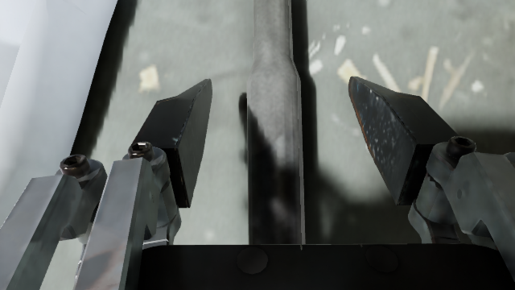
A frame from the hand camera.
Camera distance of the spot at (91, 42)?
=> around 146 mm
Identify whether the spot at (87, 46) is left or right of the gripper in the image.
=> left
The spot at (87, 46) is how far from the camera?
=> around 143 mm
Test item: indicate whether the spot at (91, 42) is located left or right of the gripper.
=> left
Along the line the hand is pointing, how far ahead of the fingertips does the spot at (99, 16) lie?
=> around 34 mm
